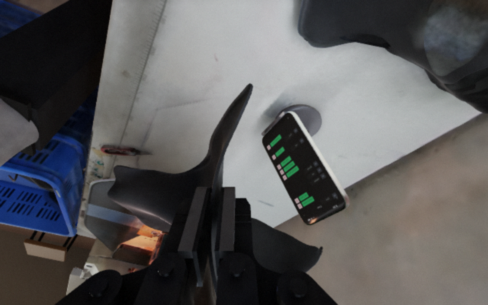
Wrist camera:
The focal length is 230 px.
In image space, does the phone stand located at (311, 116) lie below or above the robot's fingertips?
above
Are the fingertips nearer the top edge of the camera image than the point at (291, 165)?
no
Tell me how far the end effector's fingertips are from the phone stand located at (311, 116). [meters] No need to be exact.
0.32 meters
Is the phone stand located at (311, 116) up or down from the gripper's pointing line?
down
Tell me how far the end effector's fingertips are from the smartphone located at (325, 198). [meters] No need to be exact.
0.24 meters
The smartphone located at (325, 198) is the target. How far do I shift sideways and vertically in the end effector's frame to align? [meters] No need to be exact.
right: 0.12 meters; down: 0.13 meters
